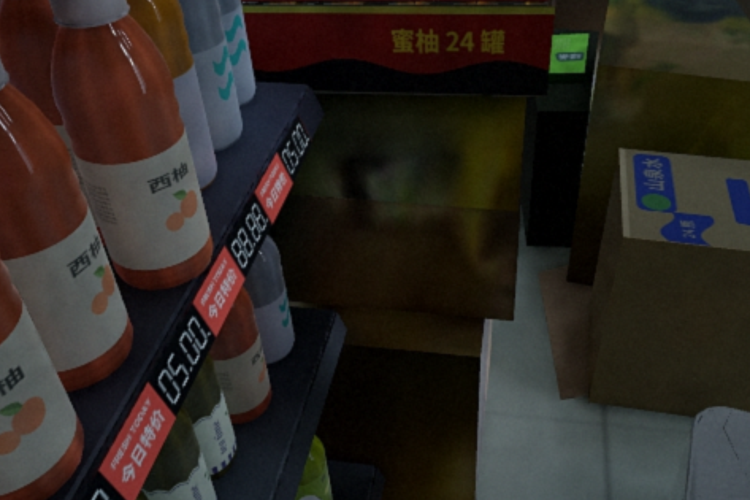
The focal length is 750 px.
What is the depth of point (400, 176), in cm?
87.2
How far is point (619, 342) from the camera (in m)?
1.25
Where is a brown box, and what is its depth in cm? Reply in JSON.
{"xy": [668, 296], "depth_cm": 117.7}
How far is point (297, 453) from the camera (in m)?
0.76
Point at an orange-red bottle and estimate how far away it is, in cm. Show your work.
Position in the image: (137, 153)
Endpoints: (71, 144), (178, 108)
Size in the image = √((178 − 71)² + (144 − 108)²) = 113 px
True size ≈ 6.4 cm
Distance = focal length × true size ÷ size in the image = 750 × 6.4 ÷ 113 = 42.5 cm
